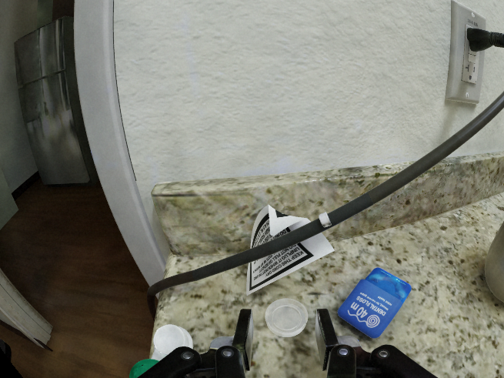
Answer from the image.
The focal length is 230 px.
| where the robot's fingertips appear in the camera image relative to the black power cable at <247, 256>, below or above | Below |
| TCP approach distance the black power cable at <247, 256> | 6 mm |
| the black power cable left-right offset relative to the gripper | Left by 23 mm |
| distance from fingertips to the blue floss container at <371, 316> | 63 mm |
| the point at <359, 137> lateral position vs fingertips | Right by 70 mm |
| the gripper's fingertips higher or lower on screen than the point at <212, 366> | Higher |
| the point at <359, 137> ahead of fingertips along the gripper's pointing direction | 80 mm |
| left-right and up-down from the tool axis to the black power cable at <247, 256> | Left by 23 mm and up by 43 mm |
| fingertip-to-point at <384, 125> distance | 183 mm |
